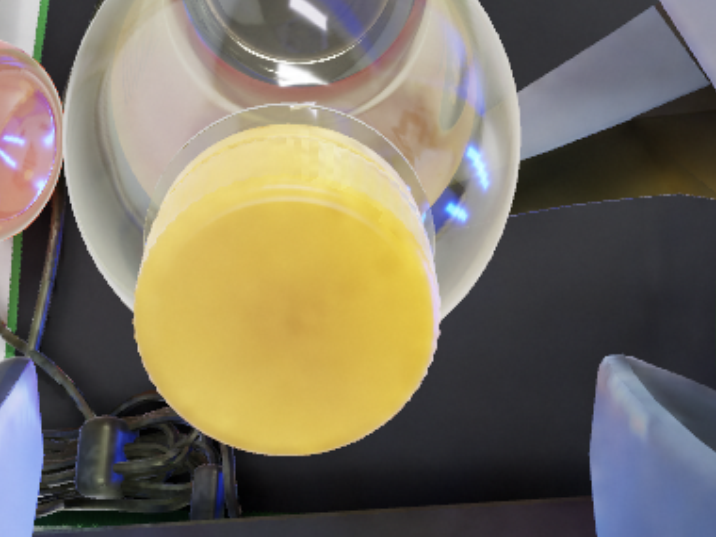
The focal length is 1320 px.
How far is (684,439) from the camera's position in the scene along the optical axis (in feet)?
0.286

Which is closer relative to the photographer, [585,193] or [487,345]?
[585,193]

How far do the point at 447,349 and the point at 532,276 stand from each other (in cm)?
3.3

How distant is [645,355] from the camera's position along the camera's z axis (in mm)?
355

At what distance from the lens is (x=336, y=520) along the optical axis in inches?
14.07

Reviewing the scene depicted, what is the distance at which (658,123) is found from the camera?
0.682 ft

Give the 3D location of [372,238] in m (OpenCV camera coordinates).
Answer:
(0.001, -0.003, 0.126)

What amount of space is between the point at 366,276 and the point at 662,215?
25.1cm

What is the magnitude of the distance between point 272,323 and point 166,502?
29.0 centimetres

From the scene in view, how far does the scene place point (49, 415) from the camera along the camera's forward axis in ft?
1.469

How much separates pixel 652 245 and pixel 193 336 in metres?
0.253

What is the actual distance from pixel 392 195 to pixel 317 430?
2.5 centimetres

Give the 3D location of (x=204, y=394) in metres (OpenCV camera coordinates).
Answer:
(-0.015, 0.013, 0.131)

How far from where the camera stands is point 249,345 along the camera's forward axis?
13.0 cm

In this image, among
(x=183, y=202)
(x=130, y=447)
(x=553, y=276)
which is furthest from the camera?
(x=130, y=447)

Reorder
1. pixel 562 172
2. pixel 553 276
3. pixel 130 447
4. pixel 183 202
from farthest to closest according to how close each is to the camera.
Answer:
pixel 130 447 > pixel 553 276 > pixel 562 172 > pixel 183 202

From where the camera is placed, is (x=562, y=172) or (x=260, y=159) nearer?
(x=260, y=159)

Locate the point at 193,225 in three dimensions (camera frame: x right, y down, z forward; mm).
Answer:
(-16, -4, 125)

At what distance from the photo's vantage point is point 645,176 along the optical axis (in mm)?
216

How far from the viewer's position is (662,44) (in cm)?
23.0

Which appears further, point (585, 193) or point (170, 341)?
point (585, 193)

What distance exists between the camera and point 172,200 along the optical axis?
133 mm
